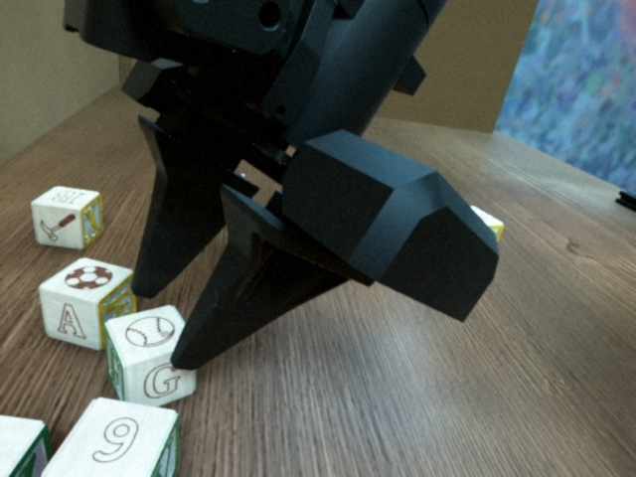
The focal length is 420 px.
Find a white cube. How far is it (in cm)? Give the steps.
Position in the image: (62, 229)
Edges: (67, 188), (67, 247)
Size in pixels = 247 - 188 = 59 px
True size: about 4.1 cm
Distance from the camera = focal length * true size / size in pixels = 420 * 4.1 / 59 = 29.2 cm
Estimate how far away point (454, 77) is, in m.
0.890
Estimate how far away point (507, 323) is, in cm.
28.1
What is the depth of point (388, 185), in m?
0.089
